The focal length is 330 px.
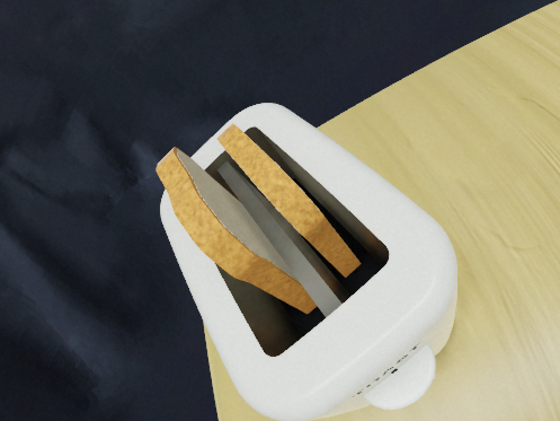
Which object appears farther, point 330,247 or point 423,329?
point 330,247

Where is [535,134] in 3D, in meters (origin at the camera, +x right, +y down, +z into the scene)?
(0.273, -0.082, 0.277)

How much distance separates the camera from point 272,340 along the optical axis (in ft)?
0.55

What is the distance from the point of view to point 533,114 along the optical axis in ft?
0.94

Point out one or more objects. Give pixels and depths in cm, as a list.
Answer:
- toast slice (292, 202): 15.1 cm

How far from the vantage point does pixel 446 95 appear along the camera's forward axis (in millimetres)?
357

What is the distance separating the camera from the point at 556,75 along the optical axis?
0.29 m

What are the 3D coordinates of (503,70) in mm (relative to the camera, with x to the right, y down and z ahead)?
(282, -177, 331)

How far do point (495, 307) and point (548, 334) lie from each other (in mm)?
55

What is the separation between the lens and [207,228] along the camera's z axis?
0.14m

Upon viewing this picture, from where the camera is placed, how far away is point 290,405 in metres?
0.13

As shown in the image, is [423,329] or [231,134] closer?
[423,329]

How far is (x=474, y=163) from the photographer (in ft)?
0.99

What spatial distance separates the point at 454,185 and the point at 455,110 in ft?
0.34

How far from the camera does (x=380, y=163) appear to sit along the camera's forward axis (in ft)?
1.18

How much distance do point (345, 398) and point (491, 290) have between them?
0.19 metres

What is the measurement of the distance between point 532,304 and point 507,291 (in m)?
0.03

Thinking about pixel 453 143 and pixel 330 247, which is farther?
pixel 453 143
